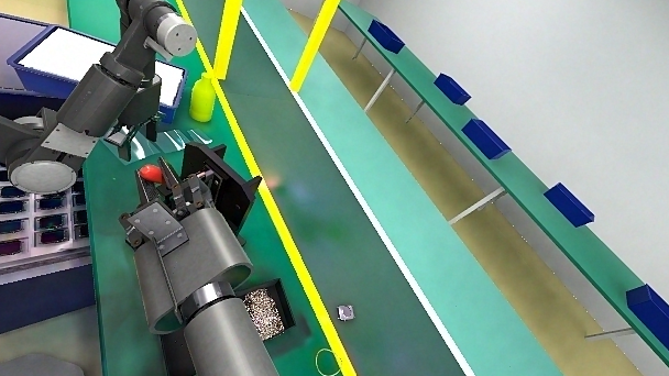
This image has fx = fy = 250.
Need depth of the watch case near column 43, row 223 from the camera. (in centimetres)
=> about 74.8 cm
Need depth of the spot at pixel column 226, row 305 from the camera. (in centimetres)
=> about 20.7 cm
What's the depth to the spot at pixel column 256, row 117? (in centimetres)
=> about 100.3 cm
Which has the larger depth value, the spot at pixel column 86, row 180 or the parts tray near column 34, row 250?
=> the parts tray near column 34, row 250
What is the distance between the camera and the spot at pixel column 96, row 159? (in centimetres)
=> about 61.1 cm
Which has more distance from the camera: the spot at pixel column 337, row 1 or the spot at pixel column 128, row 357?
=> the spot at pixel column 337, row 1
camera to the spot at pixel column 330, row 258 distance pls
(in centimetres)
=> about 76.2 cm
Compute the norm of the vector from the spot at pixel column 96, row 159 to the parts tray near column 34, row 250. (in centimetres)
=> about 35.8 cm
